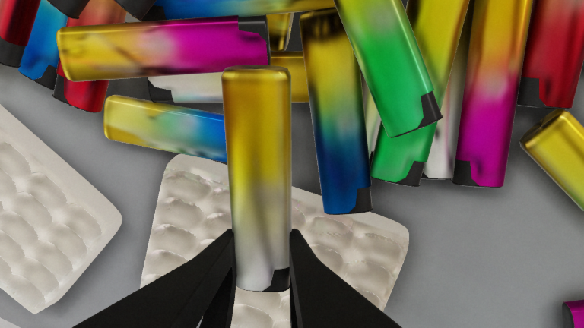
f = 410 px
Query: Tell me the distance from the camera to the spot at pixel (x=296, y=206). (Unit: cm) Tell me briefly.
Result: I'd estimate 18.0cm.
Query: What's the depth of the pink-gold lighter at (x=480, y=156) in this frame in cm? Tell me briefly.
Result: I'd say 16.4cm.
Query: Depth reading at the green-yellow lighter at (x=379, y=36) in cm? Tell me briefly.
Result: 14.0cm from the camera.
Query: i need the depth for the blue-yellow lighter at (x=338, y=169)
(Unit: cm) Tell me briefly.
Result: Roughly 16.4cm from the viewpoint.
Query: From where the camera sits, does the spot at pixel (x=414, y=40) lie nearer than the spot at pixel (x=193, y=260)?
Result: Nope
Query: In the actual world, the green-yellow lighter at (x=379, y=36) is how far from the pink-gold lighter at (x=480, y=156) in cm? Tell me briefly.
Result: Roughly 6.6cm in a straight line.
